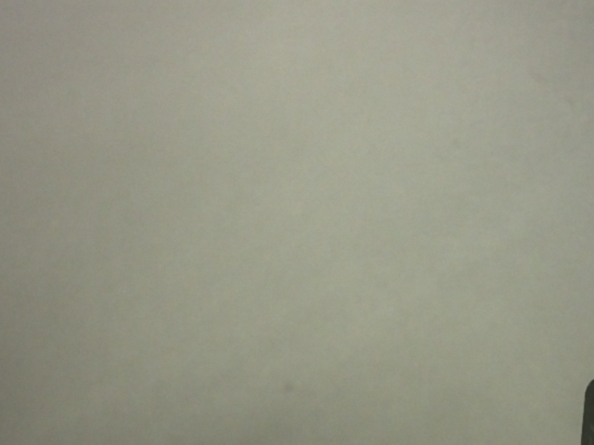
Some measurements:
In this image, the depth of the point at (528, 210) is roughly 23.2 centimeters.
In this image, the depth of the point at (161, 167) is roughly 25.3 centimeters.
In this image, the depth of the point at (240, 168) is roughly 25.0 centimeters.
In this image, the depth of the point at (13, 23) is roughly 30.0 centimeters.
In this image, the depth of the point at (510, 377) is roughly 20.2 centimeters.
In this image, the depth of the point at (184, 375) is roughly 21.0 centimeters.
